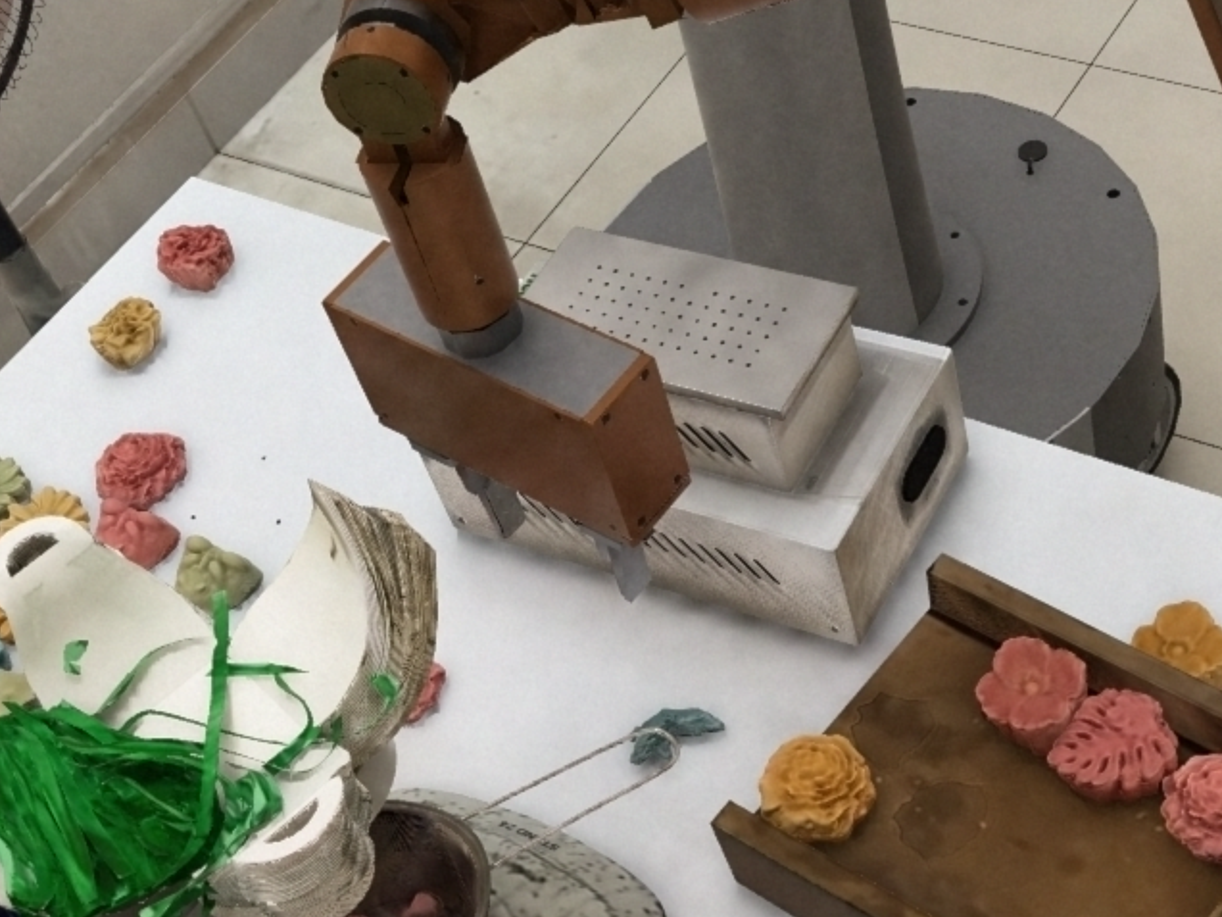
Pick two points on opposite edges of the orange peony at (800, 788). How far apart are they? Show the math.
Actual size ≈ 5.6 cm
Edge pixels: (758, 788), (873, 788)
Size in pixels = 873 − 758 = 115 px
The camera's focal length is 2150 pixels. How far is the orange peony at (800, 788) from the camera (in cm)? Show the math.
Distance = focal length × actual size / size in pixels = 2150 × 5.6 / 115 = 104.7 cm
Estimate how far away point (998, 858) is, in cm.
101.2
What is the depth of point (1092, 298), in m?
1.876
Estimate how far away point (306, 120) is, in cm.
280.2
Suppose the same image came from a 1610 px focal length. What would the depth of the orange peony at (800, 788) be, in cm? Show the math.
Distance = focal length × actual size / size in pixels = 1610 × 5.6 / 115 = 78.4 cm
